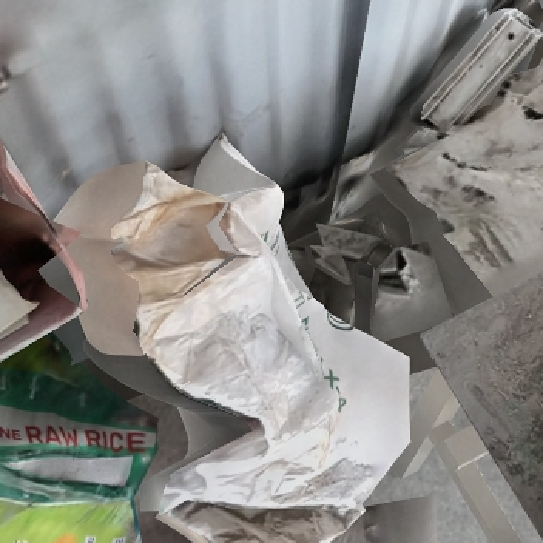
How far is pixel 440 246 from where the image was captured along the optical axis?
1326 millimetres

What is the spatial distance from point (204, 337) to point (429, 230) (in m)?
0.49

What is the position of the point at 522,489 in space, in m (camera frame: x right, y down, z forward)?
(0.255, 0.222, 0.915)

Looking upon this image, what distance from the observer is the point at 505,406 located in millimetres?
950

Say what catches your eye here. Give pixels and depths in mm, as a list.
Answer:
- crumpled sack (141,290): 955 mm
- white woven sack (290,469): 1088 mm

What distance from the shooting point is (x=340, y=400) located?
1.08m

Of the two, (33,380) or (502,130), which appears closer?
(33,380)

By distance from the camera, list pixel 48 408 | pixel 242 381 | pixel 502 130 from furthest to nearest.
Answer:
pixel 502 130 > pixel 48 408 > pixel 242 381

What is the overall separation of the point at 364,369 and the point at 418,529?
0.24 m

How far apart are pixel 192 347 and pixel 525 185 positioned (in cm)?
54.6

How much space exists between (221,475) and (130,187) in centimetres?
35.8

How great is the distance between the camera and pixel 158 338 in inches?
38.41

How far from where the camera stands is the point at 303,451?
1.08 meters

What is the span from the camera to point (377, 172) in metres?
1.49

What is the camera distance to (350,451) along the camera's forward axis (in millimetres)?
1128

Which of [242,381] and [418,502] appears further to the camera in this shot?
[418,502]

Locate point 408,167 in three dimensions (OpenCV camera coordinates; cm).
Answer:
(21.1, -16.1, 140.4)

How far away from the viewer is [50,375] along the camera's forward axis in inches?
44.74
